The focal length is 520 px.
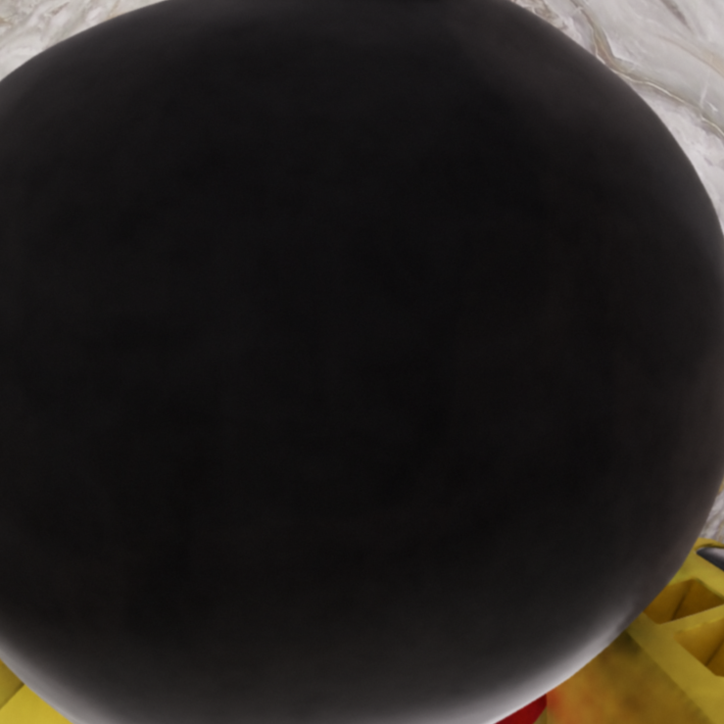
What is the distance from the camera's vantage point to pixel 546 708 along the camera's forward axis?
0.06 m

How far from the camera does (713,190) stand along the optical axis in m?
0.29

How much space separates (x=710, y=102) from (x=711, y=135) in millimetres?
26

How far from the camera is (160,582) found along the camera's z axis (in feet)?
0.06

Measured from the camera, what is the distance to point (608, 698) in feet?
0.15

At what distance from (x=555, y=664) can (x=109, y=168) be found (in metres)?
0.04

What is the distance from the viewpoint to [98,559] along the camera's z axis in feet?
0.06

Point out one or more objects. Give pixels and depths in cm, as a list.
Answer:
- plush doll (463, 293): 2.1 cm

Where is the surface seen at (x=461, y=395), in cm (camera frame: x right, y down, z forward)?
(0.4, 0.1, 2.0)

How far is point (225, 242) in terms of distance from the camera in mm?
19

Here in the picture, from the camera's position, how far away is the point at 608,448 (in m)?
0.02

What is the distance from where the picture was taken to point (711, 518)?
13.10 inches

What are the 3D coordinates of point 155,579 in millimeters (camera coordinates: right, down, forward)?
(-8, 9, 19)
